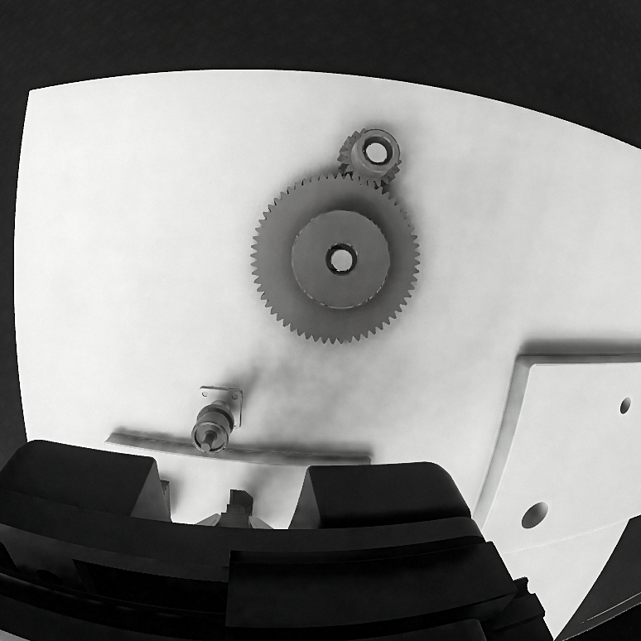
[request] How far off is the large gray gear located at (x=356, y=215) from whoever took this picture? Round it.
[reply] approx. 13 cm
[request] How far off is the small gray gear located at (x=353, y=148) from whoever took this picture? Round it.
[reply] approx. 13 cm
[request] How far off is the spot at pixel (x=537, y=320) from whoever took this picture? Round it.
[reply] approx. 16 cm
[request] How far off is the spot at pixel (x=469, y=53) from whoever took this picture? Round it.
[reply] approx. 15 cm
[request] How far off is the spot at pixel (x=182, y=543) from whoever took this picture? Round it.
[reply] approx. 3 cm
[request] How far off is the spot at pixel (x=49, y=118) from whoever took this picture? Round it.
[reply] approx. 13 cm
